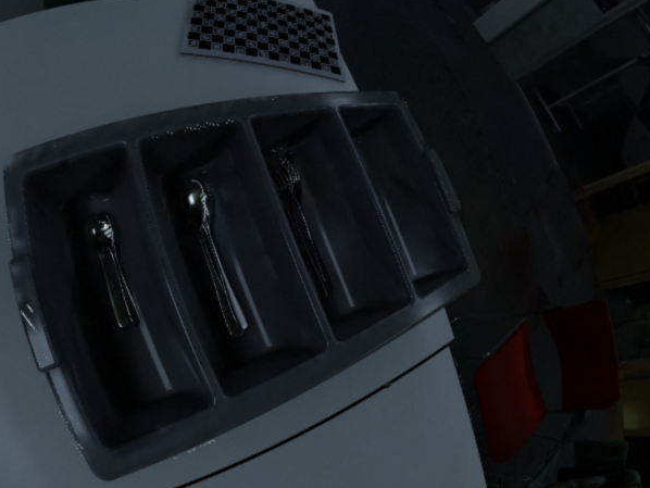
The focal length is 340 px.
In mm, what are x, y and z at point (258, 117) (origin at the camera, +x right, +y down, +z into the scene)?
(-75, -142, 360)

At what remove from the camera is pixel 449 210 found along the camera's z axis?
45.4 cm

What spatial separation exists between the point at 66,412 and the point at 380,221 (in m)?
0.381

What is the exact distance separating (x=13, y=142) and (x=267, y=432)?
0.501 m

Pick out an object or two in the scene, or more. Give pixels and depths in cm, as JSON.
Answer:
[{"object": "grey cutlery tray", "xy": [62, 297], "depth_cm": 26.5}, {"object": "red chair", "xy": [508, 393], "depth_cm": 98.4}, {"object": "metal utensil", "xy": [202, 209], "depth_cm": 37.7}, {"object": "shiny utensil", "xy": [88, 232], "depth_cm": 32.0}, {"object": "flat rectangular panel", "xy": [287, 25], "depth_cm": 54.7}]

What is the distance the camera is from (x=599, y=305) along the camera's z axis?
2.942 feet

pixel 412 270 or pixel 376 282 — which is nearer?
pixel 376 282

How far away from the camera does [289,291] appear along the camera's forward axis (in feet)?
1.173

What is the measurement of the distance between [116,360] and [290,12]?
656 mm

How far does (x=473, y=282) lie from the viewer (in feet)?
1.465

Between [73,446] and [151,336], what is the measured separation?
16.9 cm

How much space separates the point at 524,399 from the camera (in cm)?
103.2

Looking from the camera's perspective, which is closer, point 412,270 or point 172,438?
point 172,438

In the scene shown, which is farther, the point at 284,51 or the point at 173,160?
the point at 284,51

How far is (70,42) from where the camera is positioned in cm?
35.6

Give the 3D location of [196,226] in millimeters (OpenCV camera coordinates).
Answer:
(-153, -21, 382)

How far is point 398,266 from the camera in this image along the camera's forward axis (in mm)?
393

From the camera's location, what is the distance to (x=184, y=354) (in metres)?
0.311
